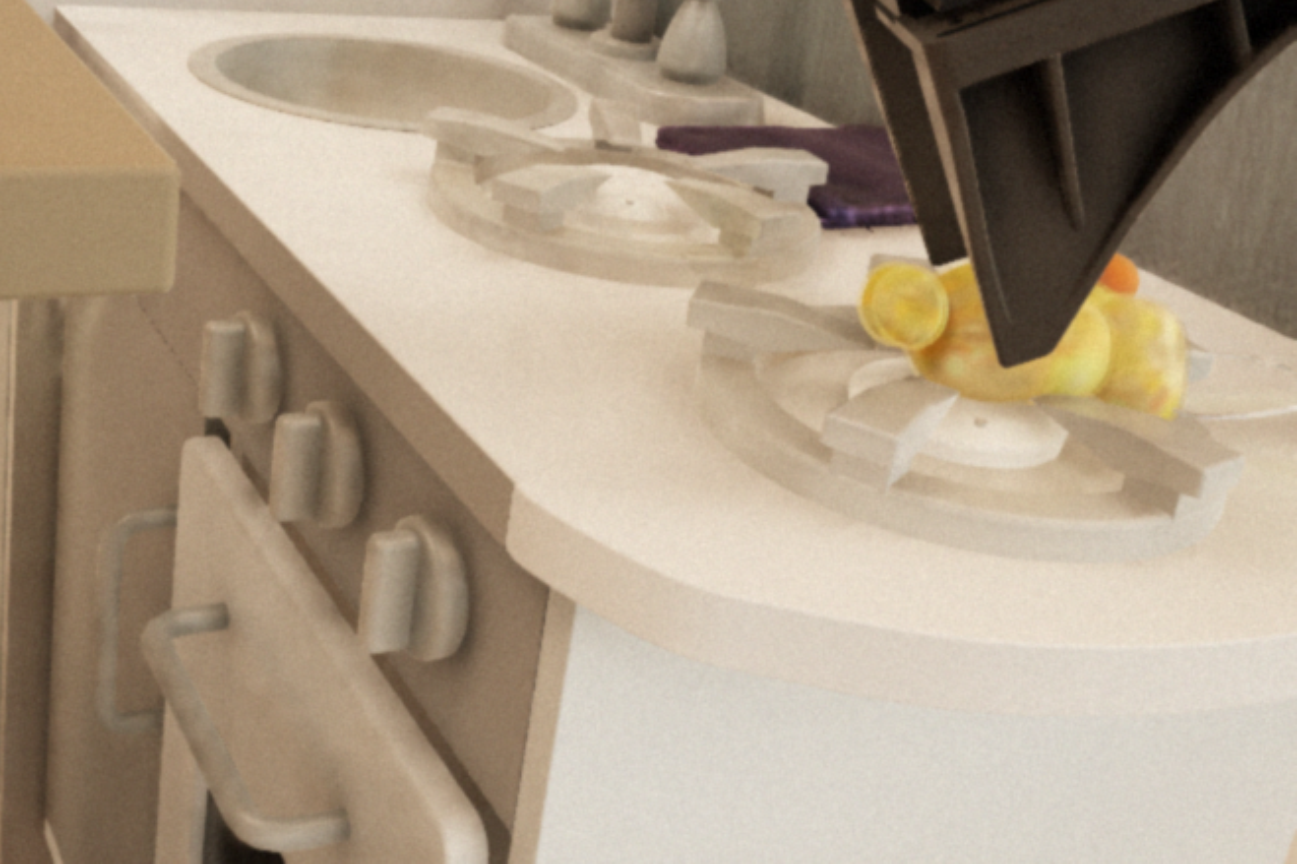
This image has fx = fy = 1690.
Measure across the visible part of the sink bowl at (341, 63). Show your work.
Actual size ≈ 16.1 cm
Edge pixels: (187, 61), (578, 105)
Size in pixels = √((578 − 187)² + (105 − 61)²) = 393 px
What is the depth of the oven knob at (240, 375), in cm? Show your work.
Actual size ≈ 3.5 cm
Edge pixels: (240, 312), (240, 418)
Size in pixels = 418 − 312 = 106 px
Distance from the camera = focal length × actual size ÷ size in pixels = 1690 × 3.5 ÷ 106 = 55.8 cm
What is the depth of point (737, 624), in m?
0.339
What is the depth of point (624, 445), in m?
0.397
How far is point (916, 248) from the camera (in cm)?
58.1
